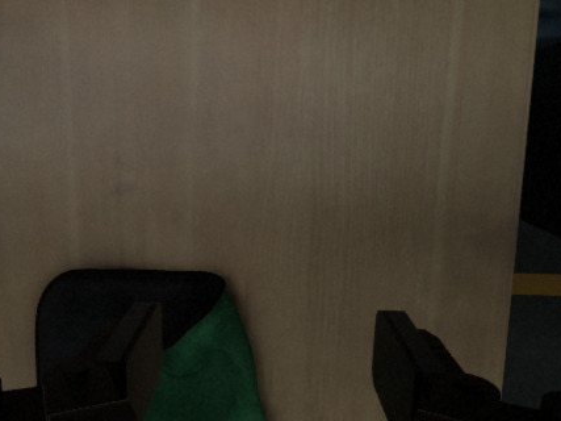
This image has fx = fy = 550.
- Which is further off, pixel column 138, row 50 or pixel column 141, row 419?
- pixel column 138, row 50
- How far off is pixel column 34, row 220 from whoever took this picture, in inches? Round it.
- 17 inches
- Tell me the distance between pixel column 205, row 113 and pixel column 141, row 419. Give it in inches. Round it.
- 12 inches
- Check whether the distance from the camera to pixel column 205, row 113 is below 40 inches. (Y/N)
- Y
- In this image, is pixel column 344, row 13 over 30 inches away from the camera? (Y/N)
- N
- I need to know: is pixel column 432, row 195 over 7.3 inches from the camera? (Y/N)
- Y
